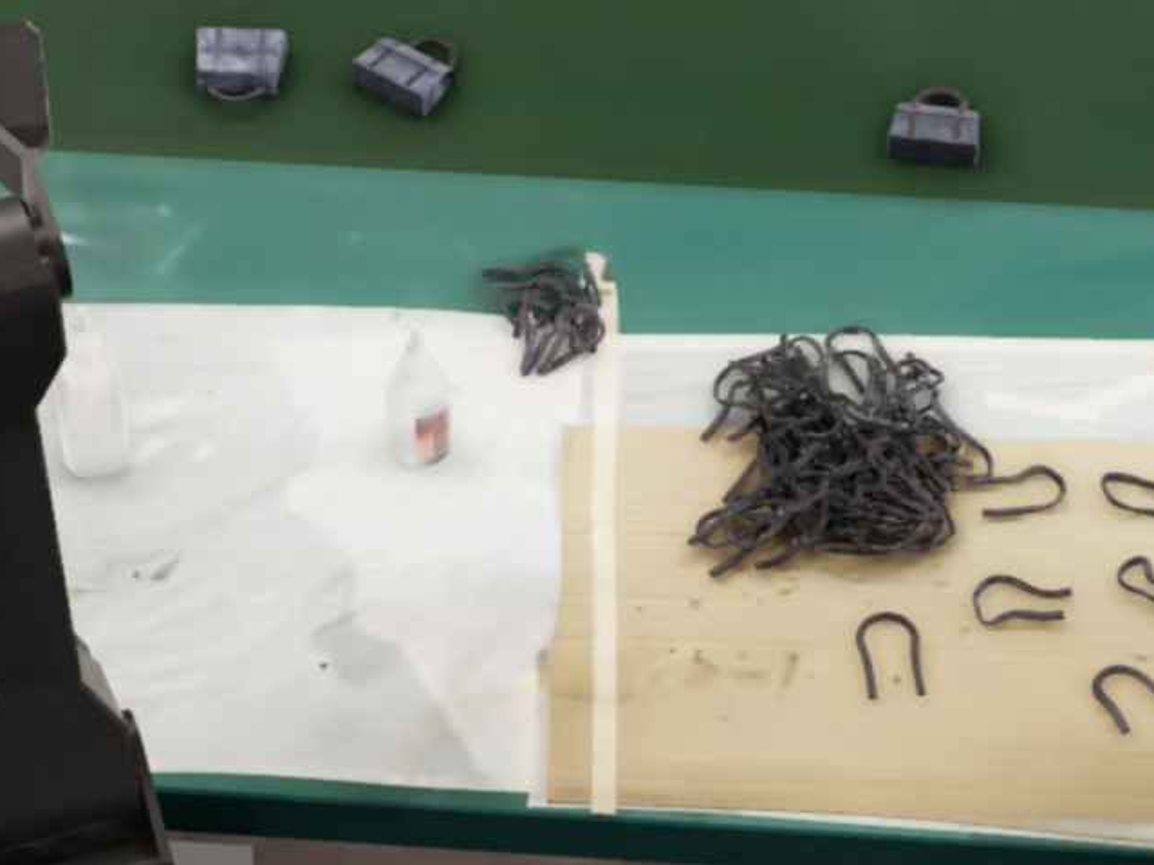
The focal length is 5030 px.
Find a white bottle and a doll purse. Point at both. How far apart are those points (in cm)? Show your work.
White bottle: pixel (93, 445), depth ≈ 240.9 cm
Doll purse: pixel (251, 58), depth ≈ 258.7 cm
Difference in the image plane ≈ 21.8 cm
Depth difference = 258.7 - 240.9 = 17.8 cm
Straight-line distance = sqrt(difference in the image plane^2 + depth difference^2) = sqrt(21.8^2 + 17.8^2) = 28.1 cm
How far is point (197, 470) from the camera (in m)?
2.433
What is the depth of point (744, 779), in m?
2.312
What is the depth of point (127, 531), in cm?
240.8
